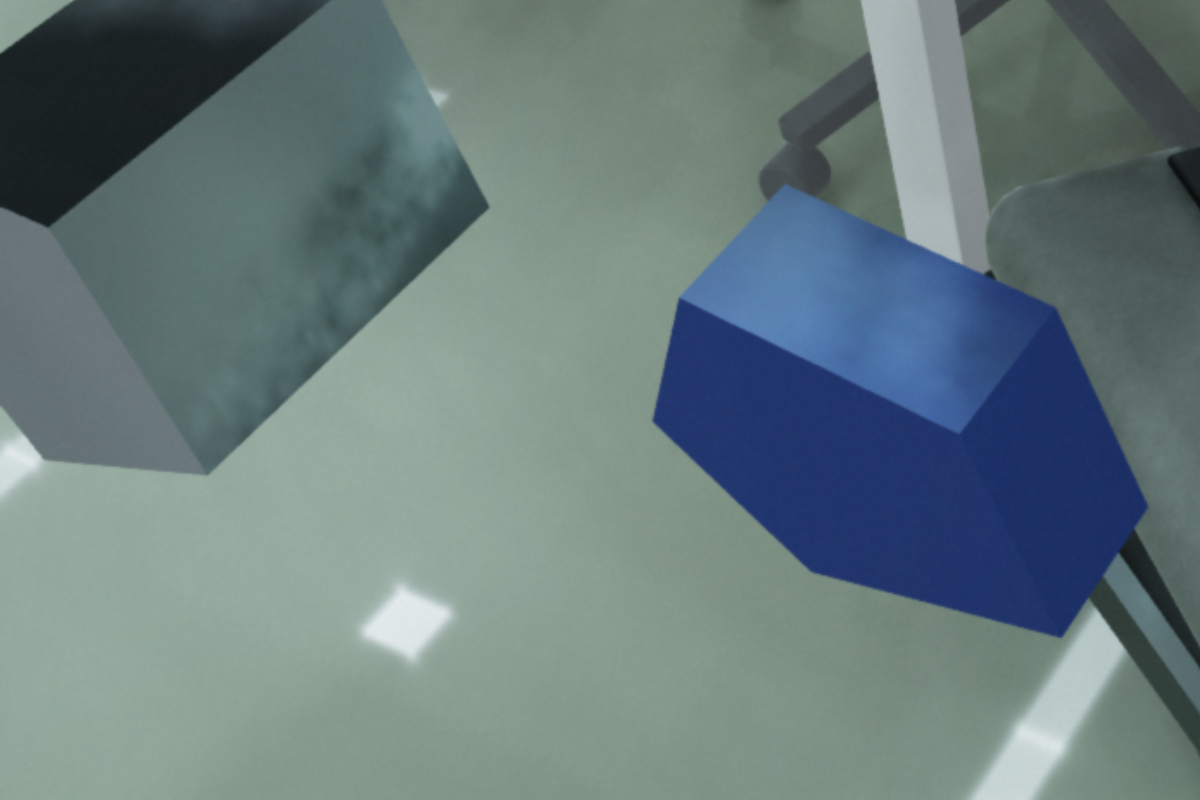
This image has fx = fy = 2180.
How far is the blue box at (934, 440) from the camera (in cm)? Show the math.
Real span: about 15.4 cm
Endpoints: (673, 321), (1132, 530)
Span in the image = sqrt((1132 - 673)^2 + (530 - 321)^2) = 504 px
Depth = focal length * real span / span in the image = 2180 * 15.4 / 504 = 66.6 cm
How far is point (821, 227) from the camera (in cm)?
66.6
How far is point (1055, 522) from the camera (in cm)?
64.2
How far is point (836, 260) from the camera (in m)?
0.656
